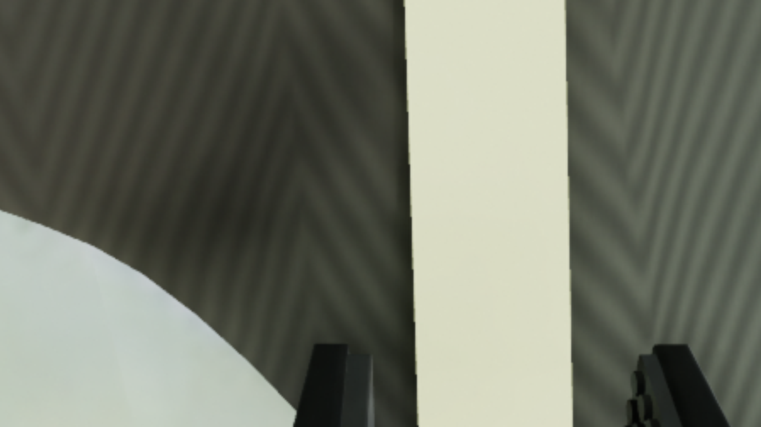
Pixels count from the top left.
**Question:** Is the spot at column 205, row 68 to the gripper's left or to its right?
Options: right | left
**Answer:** left

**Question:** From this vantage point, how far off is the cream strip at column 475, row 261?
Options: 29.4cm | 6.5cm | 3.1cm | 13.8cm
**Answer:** 13.8cm

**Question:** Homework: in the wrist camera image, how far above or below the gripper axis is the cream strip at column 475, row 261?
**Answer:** Up by 0.4cm.

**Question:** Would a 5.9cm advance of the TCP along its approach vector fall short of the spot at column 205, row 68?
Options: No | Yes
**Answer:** No

